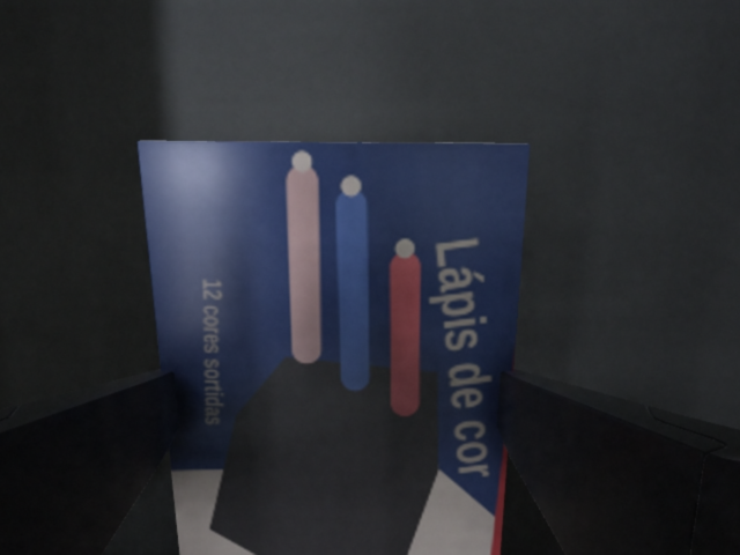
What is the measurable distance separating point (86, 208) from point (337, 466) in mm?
164

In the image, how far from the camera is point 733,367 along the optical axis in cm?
20.1

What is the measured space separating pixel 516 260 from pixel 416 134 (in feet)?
0.349

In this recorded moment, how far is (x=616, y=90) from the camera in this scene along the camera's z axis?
0.565 ft

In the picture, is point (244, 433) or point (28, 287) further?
point (28, 287)

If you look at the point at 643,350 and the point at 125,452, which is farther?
the point at 643,350

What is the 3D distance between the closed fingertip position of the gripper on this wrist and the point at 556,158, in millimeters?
152

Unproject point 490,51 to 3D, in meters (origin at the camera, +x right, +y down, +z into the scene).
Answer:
(0.053, -0.100, 0.165)

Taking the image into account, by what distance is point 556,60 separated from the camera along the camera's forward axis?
168 millimetres

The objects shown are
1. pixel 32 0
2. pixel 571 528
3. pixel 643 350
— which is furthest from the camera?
pixel 643 350

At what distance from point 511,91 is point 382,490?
0.552ft

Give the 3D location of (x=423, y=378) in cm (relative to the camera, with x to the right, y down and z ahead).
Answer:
(1.2, 2.4, 8.6)

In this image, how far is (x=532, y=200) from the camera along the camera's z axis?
0.584ft

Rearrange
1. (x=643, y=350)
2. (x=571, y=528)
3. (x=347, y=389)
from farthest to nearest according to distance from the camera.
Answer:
(x=643, y=350)
(x=347, y=389)
(x=571, y=528)

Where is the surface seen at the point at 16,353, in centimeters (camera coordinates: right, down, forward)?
(-17.6, 3.8, 17.1)

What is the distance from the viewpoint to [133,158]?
0.526ft

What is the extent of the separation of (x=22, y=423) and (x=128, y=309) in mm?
143

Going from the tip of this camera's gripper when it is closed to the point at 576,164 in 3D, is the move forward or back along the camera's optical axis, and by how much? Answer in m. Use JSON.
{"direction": "forward", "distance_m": 0.084}

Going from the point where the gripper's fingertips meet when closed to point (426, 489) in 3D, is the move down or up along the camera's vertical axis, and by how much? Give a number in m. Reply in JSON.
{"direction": "down", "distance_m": 0.024}

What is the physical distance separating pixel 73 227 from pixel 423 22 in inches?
7.26

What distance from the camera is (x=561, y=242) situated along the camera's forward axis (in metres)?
0.182

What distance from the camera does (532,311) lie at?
18.8cm

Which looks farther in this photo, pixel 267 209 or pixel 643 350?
pixel 643 350

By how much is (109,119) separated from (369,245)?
0.154m

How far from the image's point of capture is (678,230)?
0.610 feet

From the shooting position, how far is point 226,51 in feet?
0.512

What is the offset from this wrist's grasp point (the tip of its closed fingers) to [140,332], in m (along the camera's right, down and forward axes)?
(-0.104, -0.001, 0.082)
